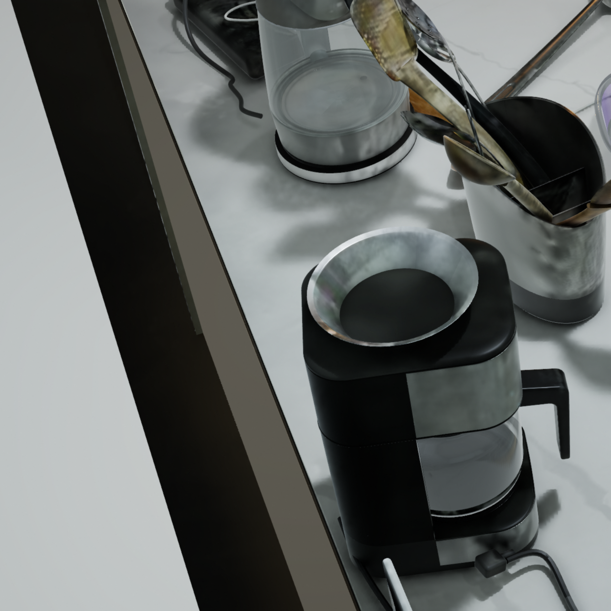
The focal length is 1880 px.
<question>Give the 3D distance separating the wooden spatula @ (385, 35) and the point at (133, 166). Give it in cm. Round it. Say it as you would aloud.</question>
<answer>one hundred ninety-one centimetres</answer>
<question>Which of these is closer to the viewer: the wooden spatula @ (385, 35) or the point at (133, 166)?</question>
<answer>the wooden spatula @ (385, 35)</answer>
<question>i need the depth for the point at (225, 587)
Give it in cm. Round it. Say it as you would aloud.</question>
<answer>two hundred eighty-two centimetres</answer>
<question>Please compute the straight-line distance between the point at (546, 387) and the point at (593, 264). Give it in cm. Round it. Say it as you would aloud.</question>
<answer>twenty-three centimetres</answer>
